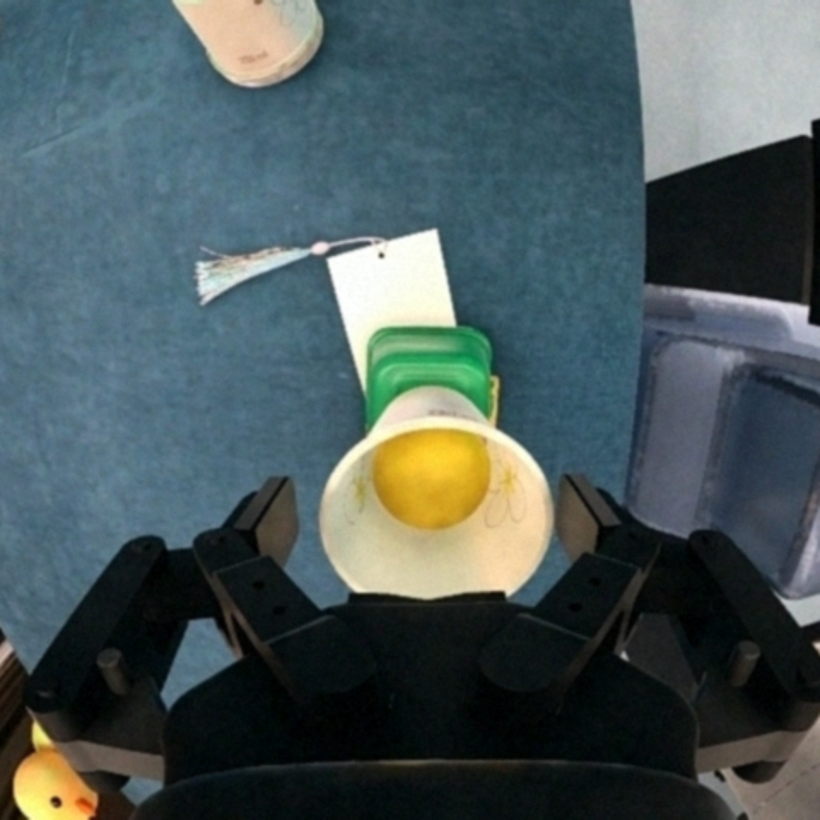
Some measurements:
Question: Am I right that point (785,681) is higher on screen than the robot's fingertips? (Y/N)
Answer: N.

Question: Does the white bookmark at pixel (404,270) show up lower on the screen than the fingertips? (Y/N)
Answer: N.

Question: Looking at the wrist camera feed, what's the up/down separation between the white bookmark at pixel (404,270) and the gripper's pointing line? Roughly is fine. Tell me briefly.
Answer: Approximately 8cm up.

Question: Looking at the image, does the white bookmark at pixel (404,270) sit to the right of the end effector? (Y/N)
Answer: N

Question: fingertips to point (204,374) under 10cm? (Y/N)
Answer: N

